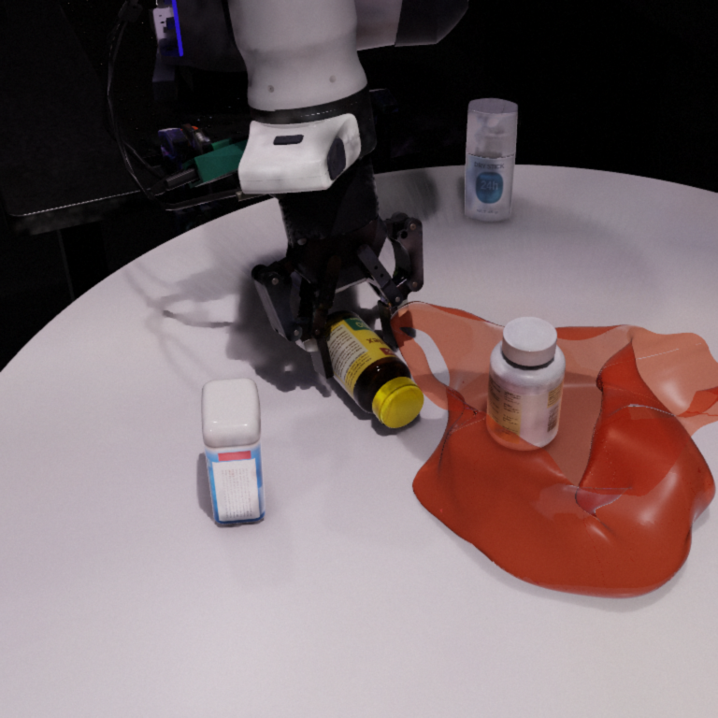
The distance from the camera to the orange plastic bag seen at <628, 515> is 745 mm.
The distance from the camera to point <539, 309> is 982 mm.
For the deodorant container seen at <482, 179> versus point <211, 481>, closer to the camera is point <211, 481>.
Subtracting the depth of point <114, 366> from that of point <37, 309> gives 1768 mm.
